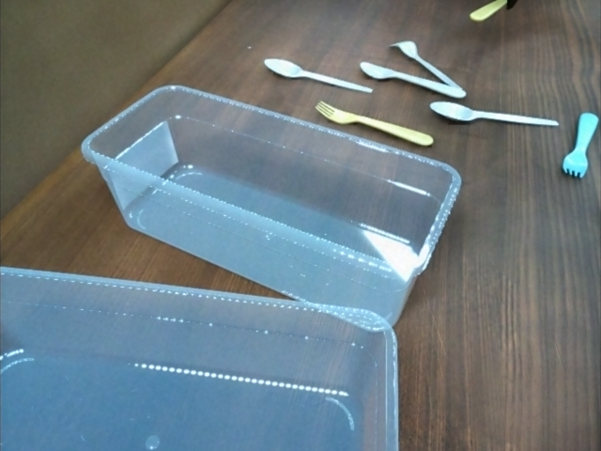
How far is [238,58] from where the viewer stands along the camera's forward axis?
73.8 centimetres

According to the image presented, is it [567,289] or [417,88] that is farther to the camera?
[417,88]

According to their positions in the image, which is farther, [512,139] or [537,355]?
[512,139]

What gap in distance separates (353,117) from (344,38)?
10.01 inches

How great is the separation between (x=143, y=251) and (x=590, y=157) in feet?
1.721

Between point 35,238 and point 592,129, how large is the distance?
0.658 metres

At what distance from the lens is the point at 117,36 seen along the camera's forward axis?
60.4cm

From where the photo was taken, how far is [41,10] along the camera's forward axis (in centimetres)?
48.1

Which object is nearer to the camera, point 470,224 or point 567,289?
point 567,289

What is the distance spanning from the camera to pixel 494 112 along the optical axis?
2.064 ft

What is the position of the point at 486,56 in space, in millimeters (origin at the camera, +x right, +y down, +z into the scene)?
(297, -269, 742)

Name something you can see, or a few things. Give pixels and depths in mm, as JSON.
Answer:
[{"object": "light blue fork", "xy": [589, 125], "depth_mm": 590}, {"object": "yellow fork", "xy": [411, 137], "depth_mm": 574}, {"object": "white spoon", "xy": [462, 114], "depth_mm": 619}, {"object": "yellow utensil", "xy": [477, 16], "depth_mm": 642}, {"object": "white fork", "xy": [410, 52], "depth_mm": 732}, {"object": "clear plastic container", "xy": [200, 152], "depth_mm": 527}]

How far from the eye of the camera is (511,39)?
2.574 feet

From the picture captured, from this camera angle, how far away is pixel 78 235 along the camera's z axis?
0.471 meters

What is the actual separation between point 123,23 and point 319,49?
12.00 inches

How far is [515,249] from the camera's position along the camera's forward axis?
0.457 m

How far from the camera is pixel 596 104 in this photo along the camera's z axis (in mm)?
642

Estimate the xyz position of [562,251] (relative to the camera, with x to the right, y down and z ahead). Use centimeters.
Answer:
(25.7, 2.5, 45.5)
